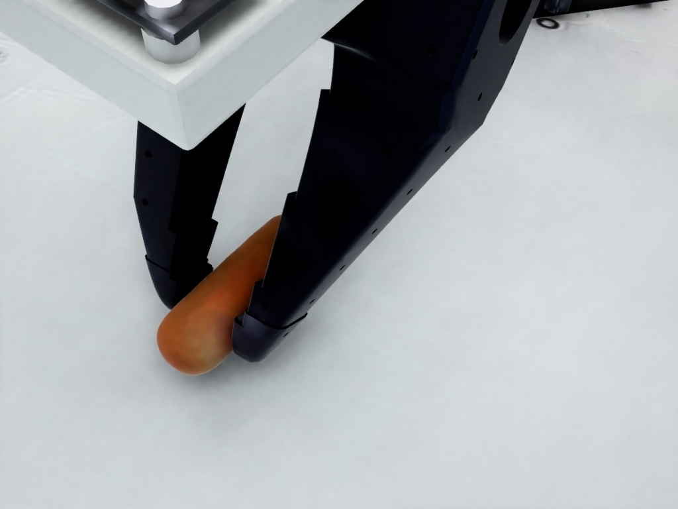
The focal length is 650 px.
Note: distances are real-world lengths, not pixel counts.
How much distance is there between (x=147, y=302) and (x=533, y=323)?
0.10 m

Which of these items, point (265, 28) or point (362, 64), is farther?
point (362, 64)

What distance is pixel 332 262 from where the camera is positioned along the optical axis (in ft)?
0.38

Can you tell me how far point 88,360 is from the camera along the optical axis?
0.15 meters

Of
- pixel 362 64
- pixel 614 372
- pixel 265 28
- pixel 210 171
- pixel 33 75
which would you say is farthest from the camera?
pixel 33 75

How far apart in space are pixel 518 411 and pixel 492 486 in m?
0.02

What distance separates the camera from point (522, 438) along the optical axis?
142mm

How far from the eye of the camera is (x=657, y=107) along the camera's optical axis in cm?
25.0

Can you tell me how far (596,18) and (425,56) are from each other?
0.25 meters

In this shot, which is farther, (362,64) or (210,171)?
(210,171)

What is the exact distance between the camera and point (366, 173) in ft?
0.34

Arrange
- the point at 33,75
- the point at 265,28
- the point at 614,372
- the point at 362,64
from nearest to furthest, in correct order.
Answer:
the point at 265,28 → the point at 362,64 → the point at 614,372 → the point at 33,75

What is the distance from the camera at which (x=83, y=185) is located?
0.19m

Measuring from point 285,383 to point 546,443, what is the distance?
5.9cm

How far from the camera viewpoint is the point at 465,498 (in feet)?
0.43

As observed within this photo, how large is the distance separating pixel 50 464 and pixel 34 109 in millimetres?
132

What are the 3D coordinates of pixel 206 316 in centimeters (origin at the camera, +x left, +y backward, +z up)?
(2.6, -12.8, -1.2)

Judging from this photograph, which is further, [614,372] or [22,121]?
[22,121]

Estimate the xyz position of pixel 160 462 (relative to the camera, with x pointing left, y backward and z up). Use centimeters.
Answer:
(3.6, -13.2, -4.2)

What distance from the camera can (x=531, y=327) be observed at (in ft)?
0.54

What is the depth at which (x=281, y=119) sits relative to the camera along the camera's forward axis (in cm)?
22.3

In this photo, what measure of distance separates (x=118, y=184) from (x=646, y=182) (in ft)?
0.55

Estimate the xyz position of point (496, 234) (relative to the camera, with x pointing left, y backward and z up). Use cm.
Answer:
(-4.6, -19.0, 0.6)
